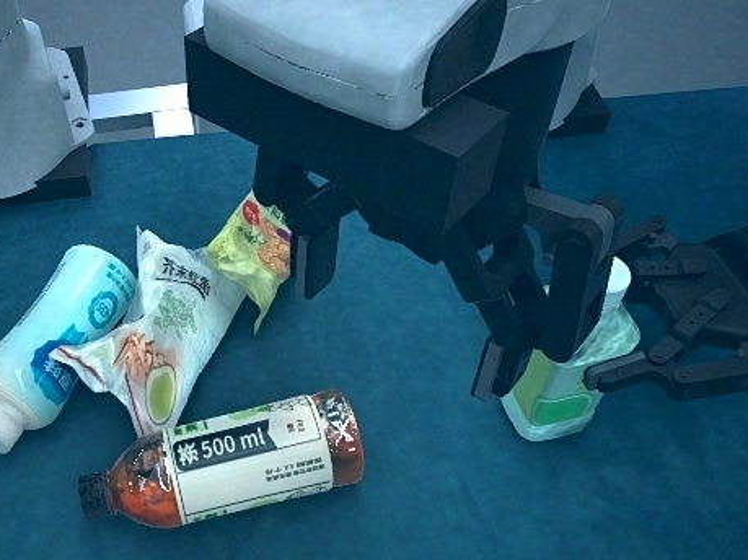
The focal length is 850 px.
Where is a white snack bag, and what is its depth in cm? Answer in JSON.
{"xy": [183, 328], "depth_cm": 65.1}
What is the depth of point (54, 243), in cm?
77.0
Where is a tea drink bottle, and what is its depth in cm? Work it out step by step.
Position in the image: (295, 463)
Edge pixels: (106, 493), (358, 432)
Span in the image = √((358 - 106)² + (493 - 432)²) = 259 px
True span ≈ 17.2 cm
Depth = focal length · true span / span in the image = 850 · 17.2 / 259 = 56.4 cm
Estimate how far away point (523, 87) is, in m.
0.252
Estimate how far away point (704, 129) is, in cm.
83.1
